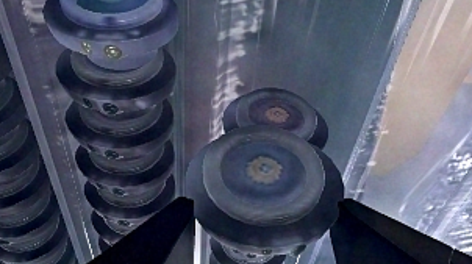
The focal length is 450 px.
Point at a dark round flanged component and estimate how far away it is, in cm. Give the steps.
Location: (247, 169)
Opposite edges: (214, 140), (315, 242)
Apparent size = √((315 - 214)² + (242 - 140)²) = 144 px
Physical size ≈ 3.5 cm
Distance = focal length · physical size / apparent size = 450 · 3.5 / 144 = 10.9 cm
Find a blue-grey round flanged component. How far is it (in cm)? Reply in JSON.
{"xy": [94, 17], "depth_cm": 12.2}
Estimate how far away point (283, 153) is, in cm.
11.5
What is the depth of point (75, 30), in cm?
12.3
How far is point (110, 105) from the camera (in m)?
0.14
